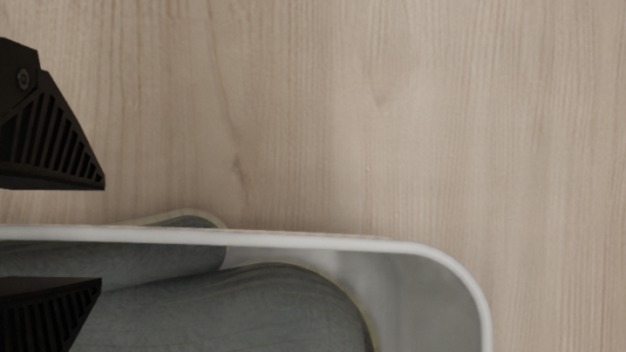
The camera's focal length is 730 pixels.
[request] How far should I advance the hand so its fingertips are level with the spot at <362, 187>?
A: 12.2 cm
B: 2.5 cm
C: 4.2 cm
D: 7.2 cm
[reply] A: 12.2 cm
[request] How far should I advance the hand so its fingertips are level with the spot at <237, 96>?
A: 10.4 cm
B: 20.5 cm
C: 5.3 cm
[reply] A: 10.4 cm
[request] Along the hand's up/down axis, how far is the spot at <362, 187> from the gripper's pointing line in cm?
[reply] 1.9 cm up.
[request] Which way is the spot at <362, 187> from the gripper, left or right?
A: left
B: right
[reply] B: right
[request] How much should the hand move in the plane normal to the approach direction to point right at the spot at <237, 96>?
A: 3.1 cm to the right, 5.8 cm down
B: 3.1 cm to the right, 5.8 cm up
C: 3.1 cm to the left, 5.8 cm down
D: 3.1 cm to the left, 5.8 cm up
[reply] B: 3.1 cm to the right, 5.8 cm up
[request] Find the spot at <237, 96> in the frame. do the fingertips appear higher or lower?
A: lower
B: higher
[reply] A: lower
